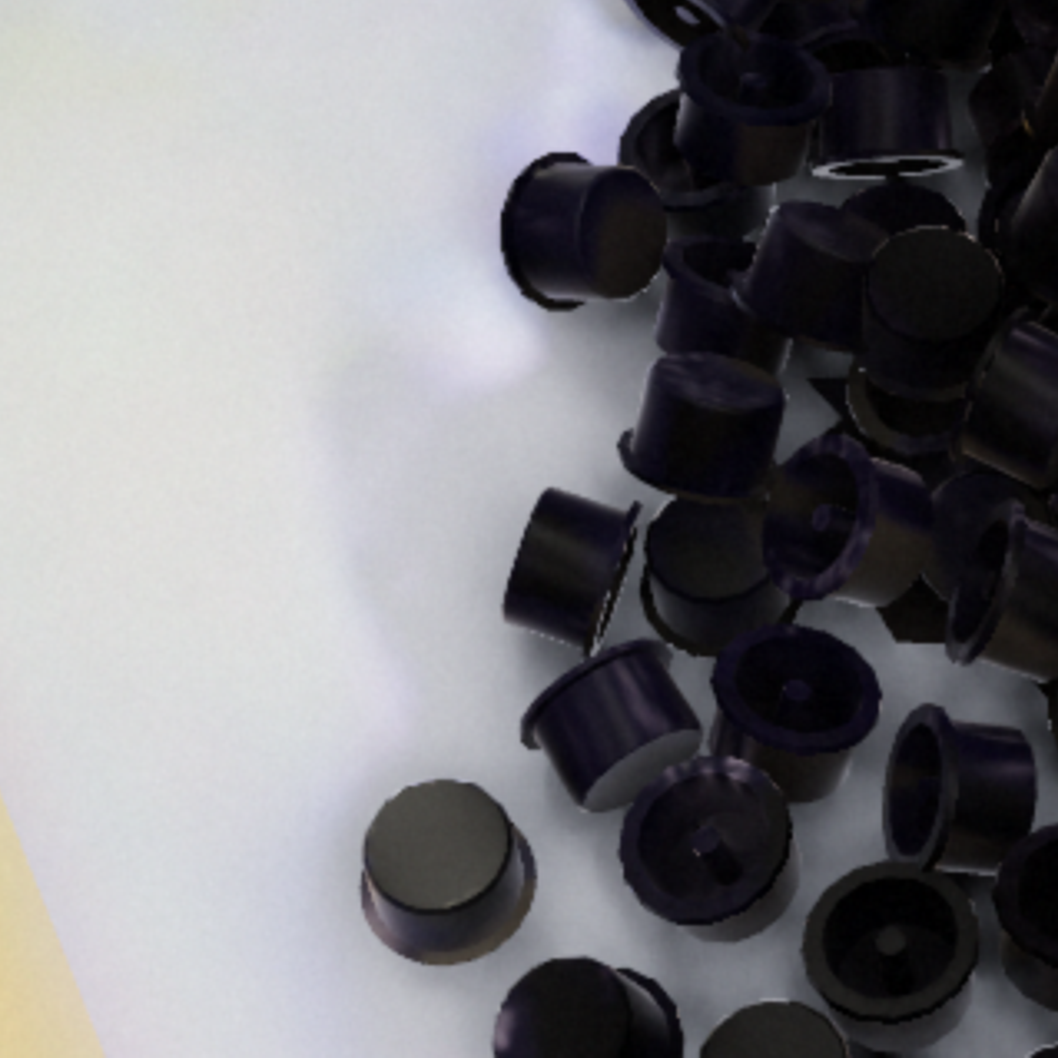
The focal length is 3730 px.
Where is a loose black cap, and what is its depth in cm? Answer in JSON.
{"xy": [412, 883], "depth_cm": 42.9}
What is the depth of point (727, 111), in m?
0.470
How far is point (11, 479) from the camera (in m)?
0.470
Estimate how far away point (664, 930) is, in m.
0.438
